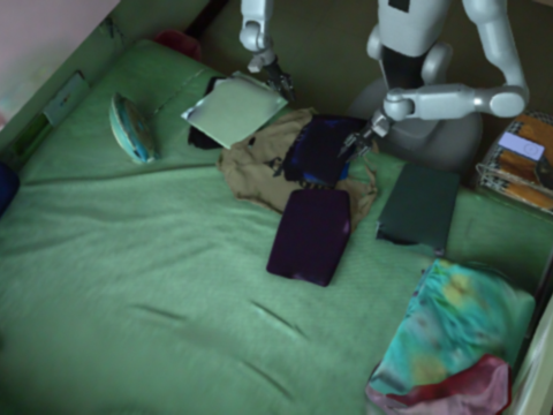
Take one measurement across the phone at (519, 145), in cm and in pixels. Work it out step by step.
Actual size: about 15.9 cm
Edges: (501, 138), (542, 155)
Size in pixels = sqrt((542 - 501)^2 + (155 - 138)^2) = 44 px
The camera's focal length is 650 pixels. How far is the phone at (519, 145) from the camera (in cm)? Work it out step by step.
Depth = focal length * actual size / size in pixels = 650 * 15.9 / 44 = 234.9 cm
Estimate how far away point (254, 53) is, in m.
2.322
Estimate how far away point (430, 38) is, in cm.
208.3
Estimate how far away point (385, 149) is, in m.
2.666
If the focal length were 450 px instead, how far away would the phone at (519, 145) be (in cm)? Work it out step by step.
Depth = focal length * actual size / size in pixels = 450 * 15.9 / 44 = 162.6 cm
